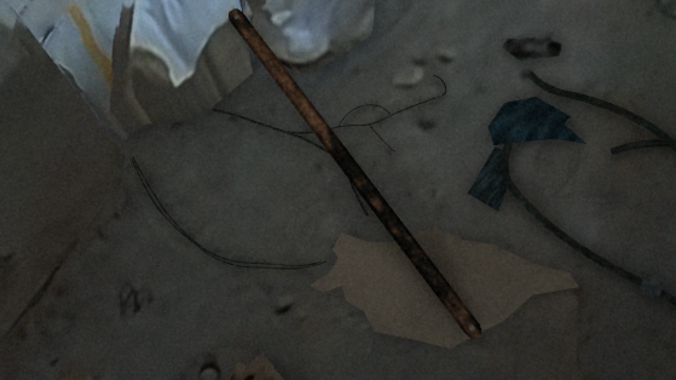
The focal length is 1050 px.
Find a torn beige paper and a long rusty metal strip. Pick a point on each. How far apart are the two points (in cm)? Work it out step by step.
Torn beige paper: pixel (388, 278), depth ≈ 75.6 cm
Long rusty metal strip: pixel (383, 208), depth ≈ 75.8 cm
Gap across the image ≈ 5.0 cm
Depth gap = 75.8 - 75.6 = 0.2 cm
Total distance = sqrt(gap across the image^2 + depth gap^2) = sqrt(5.0^2 + 0.2^2) = 5.0 cm
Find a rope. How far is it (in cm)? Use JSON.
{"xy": [541, 124], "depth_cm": 77.2}
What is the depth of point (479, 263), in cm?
74.7
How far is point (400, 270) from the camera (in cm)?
75.7
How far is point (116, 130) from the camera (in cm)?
83.8
